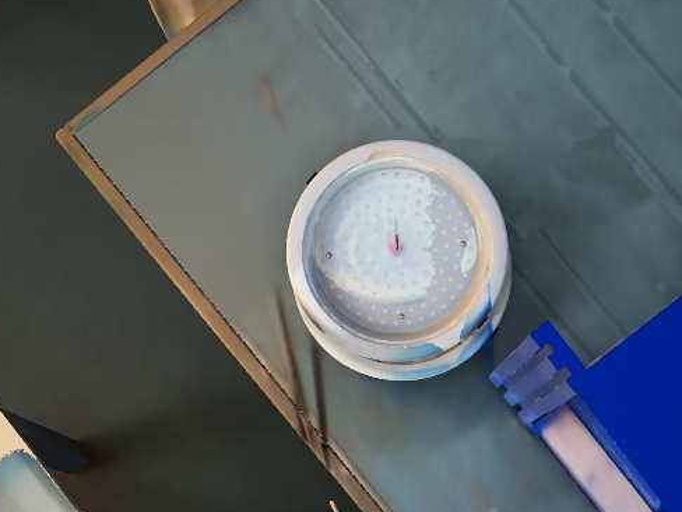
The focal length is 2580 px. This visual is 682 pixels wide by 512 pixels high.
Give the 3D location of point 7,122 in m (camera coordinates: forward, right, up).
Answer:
(2.983, -0.386, 0.155)

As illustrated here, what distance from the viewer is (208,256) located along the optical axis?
2132mm

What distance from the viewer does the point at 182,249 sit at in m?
2.133

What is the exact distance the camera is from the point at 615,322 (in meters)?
2.124

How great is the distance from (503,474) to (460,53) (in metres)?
0.352

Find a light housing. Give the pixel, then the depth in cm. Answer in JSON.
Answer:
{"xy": [407, 279], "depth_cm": 209.4}

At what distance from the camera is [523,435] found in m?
2.113

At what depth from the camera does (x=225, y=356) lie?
9.677 ft

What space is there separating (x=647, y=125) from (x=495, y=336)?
8.56 inches

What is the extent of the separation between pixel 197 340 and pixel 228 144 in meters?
0.834

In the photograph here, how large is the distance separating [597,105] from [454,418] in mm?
287

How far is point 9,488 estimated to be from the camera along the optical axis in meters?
2.105

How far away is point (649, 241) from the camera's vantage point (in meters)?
2.131

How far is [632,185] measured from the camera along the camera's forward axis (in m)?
2.137

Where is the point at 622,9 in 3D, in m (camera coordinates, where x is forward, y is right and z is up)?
(2.154, 0.235, 0.206)
